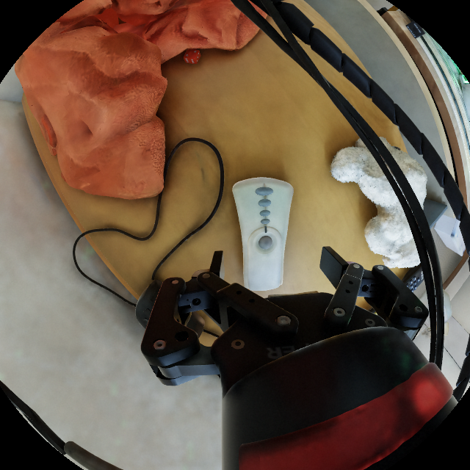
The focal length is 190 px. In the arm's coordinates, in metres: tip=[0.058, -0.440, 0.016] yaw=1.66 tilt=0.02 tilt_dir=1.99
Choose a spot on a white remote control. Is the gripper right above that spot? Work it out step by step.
White remote control: pixel (271, 195)
Spot straight below the gripper: (267, 244)
Gap right in the image ≈ 0.004 m
Gap up in the image ≈ 0.048 m
Image right, in the arm's axes = (cos(yaw), sin(yaw)) = (cos(1.66), sin(1.66)) = (-0.089, 0.996)
Image up, in the arm's axes = (-sin(yaw), cos(yaw)) = (-0.996, -0.089)
Move = gap right * image right + gap up * image up = 0.004 * (-0.089, 0.996) + 0.048 * (-0.996, -0.089) = (-0.048, 0.000) m
Goal = tip + move = (0.058, -0.440) + (-0.048, 0.000) = (0.010, -0.440) m
Distance to move = sqrt((-0.048)^2 + 0.000^2) = 0.048 m
Lined up (within 0.02 m)? 0.048 >= 0.02, so no
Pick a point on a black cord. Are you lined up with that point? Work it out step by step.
Black cord: pixel (172, 250)
Spot straight below the gripper: (267, 244)
Gap right in the image ≈ -0.109 m
Gap up in the image ≈ -0.016 m
Image right, in the arm's axes = (cos(yaw), sin(yaw)) = (cos(1.66), sin(1.66)) = (-0.089, 0.996)
Image up, in the arm's axes = (-sin(yaw), cos(yaw)) = (-0.996, -0.089)
Move = gap right * image right + gap up * image up = -0.109 * (-0.089, 0.996) + (-0.016) * (-0.996, -0.089) = (0.026, -0.107) m
Goal = tip + move = (0.058, -0.440) + (0.026, -0.107) = (0.084, -0.547) m
Distance to move = sqrt(0.026^2 + (-0.107)^2) = 0.110 m
Lined up (within 0.02 m)? 0.110 >= 0.02, so no
